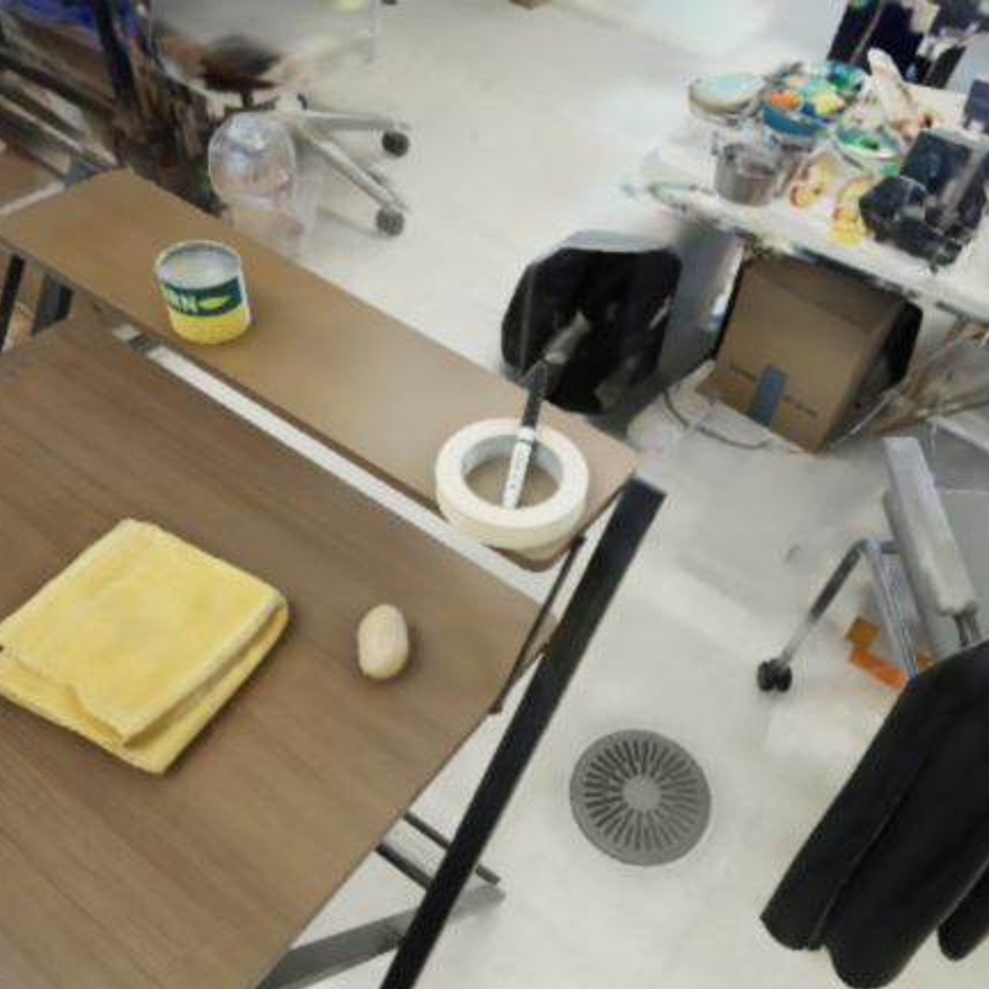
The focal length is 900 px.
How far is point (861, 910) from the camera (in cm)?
101.2
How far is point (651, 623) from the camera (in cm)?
165.2
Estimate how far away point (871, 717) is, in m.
1.59
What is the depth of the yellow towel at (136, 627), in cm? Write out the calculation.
True size ≈ 17.2 cm
Opposite edges: (81, 734), (182, 542)
Apparent size = sqrt((182 - 81)^2 + (734 - 542)^2) = 217 px
Depth = focal length * true size / apparent size = 900 * 17.2 / 217 = 71.3 cm
